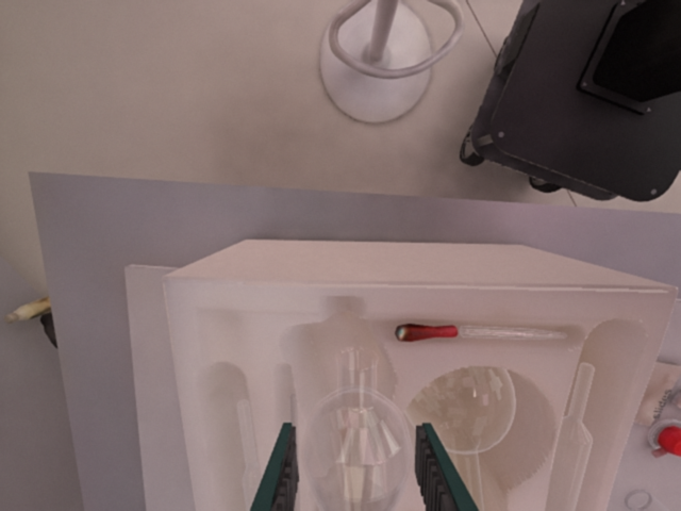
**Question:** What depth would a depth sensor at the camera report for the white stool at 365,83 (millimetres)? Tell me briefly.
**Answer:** Somewhere near 946 mm.

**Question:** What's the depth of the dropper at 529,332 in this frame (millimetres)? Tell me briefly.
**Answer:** Around 182 mm.

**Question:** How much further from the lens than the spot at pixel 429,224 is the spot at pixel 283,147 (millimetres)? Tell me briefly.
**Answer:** About 689 mm.

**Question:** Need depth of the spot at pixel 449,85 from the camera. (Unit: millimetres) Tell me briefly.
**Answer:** Looks like 978 mm.

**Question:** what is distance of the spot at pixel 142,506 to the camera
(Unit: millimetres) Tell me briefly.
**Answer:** I'd estimate 422 mm.

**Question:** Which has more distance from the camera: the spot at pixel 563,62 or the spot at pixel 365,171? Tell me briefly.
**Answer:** I think the spot at pixel 365,171.

